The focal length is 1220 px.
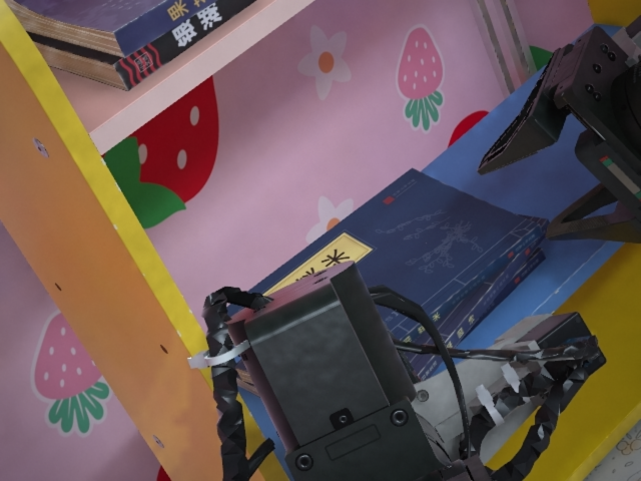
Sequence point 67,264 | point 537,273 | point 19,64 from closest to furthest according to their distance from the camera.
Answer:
point 19,64, point 67,264, point 537,273

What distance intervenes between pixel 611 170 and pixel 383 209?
0.746 ft

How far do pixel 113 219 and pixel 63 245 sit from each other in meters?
0.106

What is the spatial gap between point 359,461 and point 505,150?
0.919 feet

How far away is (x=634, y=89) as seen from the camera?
2.059ft

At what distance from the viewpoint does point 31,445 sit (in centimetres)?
89.8

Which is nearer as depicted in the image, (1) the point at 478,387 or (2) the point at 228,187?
(1) the point at 478,387

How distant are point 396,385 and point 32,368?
49.0cm

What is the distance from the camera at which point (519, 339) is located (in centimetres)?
58.4

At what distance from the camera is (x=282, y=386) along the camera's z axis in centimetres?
44.0

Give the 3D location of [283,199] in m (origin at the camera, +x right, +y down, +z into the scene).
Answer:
(-0.031, -0.035, 1.047)

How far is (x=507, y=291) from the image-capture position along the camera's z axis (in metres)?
0.766

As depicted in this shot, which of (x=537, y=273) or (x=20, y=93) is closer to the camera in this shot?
(x=20, y=93)

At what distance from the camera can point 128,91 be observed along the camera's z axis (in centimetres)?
56.3

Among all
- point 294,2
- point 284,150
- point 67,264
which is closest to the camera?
point 294,2

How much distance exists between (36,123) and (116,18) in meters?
0.061

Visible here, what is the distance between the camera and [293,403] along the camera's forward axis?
17.35 inches

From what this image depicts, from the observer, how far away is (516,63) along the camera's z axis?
1.198 metres

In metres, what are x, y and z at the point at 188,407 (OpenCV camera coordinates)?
(-0.073, 0.092, 0.674)

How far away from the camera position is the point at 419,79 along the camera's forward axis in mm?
1147

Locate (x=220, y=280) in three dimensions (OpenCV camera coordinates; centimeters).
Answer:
(-8.2, 3.3, 100.8)

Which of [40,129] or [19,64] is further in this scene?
[40,129]

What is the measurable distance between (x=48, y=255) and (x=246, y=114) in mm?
344
